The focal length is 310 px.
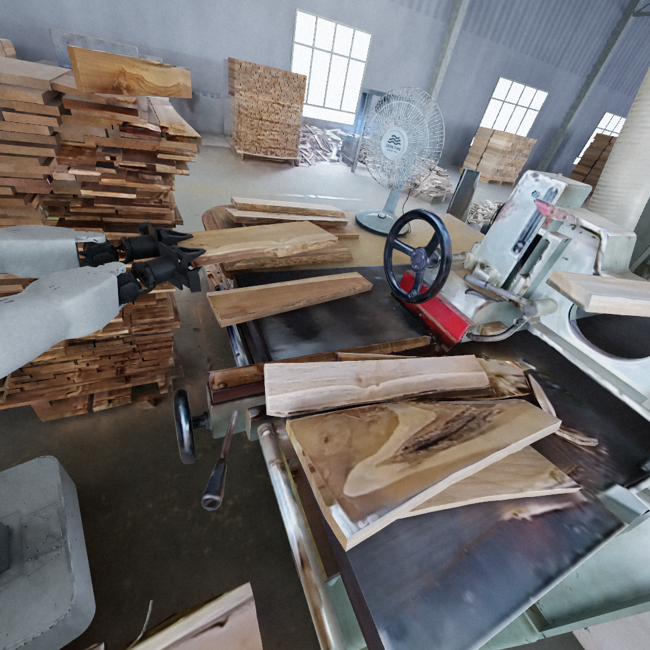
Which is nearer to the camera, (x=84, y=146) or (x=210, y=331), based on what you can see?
(x=84, y=146)

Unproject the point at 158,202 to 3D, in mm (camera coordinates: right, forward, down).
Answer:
(-559, 1027, -408)

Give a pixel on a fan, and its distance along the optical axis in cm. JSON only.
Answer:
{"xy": [400, 155], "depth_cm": 118.8}

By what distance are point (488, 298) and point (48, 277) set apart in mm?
903

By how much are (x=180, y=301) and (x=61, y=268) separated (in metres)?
1.554

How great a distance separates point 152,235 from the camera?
779mm

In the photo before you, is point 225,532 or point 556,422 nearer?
point 556,422

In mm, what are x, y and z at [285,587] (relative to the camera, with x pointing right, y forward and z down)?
(-140, 1063, 921)

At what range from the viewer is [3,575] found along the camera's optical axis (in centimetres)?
78.2

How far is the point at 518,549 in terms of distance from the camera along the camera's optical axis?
45.8cm

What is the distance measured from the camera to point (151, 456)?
4.322ft

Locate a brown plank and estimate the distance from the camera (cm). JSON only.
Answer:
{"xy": [307, 292], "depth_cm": 85.6}

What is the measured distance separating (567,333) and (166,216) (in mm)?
1196

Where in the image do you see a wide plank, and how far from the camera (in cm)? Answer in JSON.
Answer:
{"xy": [407, 454], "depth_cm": 45.6}

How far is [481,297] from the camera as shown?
29.41 inches

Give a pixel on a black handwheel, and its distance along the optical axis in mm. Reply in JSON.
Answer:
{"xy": [432, 253], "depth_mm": 751}

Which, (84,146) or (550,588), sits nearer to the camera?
(550,588)

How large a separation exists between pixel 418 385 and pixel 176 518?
112.1 centimetres

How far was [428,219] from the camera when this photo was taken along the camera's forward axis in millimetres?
682

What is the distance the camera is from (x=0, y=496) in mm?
907

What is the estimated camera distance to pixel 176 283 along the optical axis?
75.4 cm
